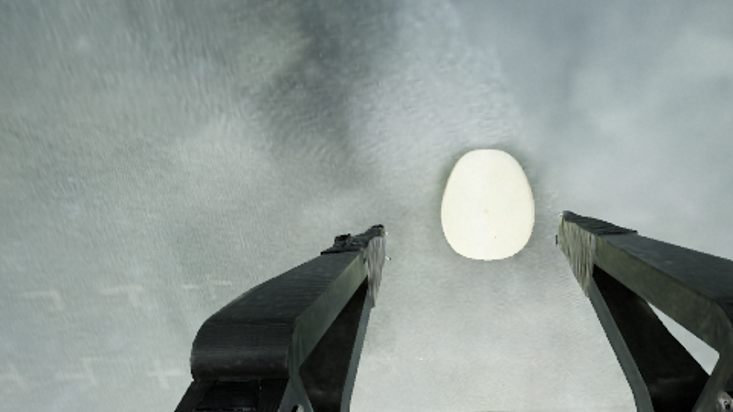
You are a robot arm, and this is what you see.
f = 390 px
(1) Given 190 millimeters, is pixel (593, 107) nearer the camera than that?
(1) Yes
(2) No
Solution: 1
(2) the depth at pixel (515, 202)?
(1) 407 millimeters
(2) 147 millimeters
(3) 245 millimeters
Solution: 2
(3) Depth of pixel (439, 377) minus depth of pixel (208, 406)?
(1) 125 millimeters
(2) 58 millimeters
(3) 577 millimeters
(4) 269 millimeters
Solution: 1
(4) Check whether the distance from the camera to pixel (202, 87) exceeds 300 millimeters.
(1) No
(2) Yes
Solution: 1
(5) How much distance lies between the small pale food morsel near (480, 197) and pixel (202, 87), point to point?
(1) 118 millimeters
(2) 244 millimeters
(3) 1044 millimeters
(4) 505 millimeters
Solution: 1
